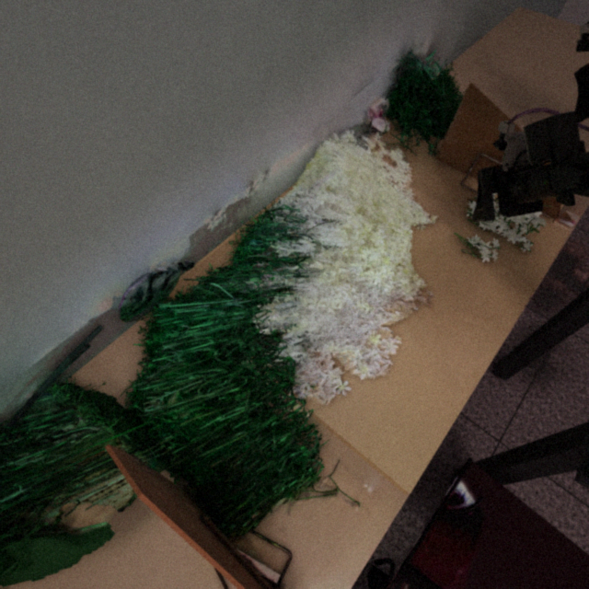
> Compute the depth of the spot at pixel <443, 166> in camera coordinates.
around 103.4 centimeters
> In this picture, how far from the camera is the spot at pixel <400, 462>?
around 64.4 centimeters
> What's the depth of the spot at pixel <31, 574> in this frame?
around 57.7 centimeters
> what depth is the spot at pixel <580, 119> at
around 89.8 centimeters
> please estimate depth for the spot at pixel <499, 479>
around 102.5 centimeters
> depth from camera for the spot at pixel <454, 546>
around 82.4 centimeters
